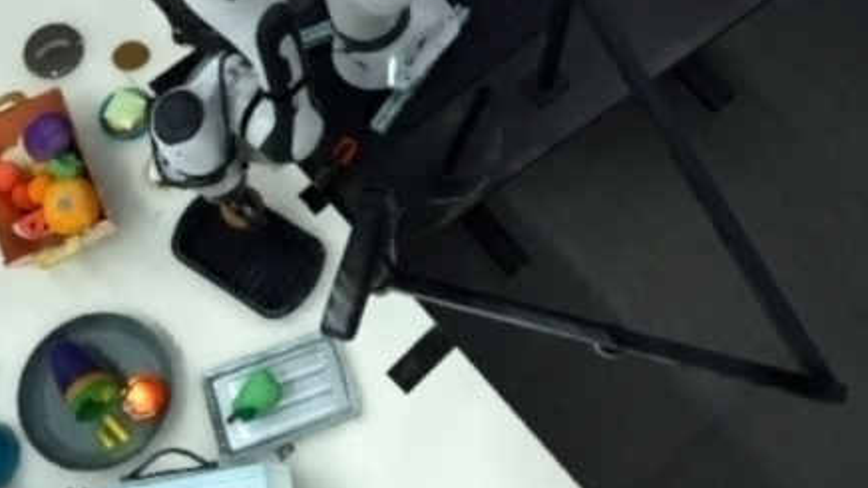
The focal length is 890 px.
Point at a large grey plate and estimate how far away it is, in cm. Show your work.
Position in the image: (64, 443)
Edge pixels: (94, 313), (94, 472)
Apparent span = 472 − 313 = 159 px
Actual span ≈ 25.0 cm
Depth = focal length × actual span / apparent span = 890 × 25.0 / 159 = 139.9 cm
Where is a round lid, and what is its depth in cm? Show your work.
Position in the image: (50, 54)
Edge pixels: (23, 51), (83, 51)
Apparent span = 83 − 23 = 60 px
Actual span ≈ 10.8 cm
Depth = focal length × actual span / apparent span = 890 × 10.8 / 60 = 160.2 cm
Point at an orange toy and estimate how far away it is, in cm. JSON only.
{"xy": [74, 194], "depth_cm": 139.8}
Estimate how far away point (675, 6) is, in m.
1.576
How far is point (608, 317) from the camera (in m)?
2.194
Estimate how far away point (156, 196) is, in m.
1.521
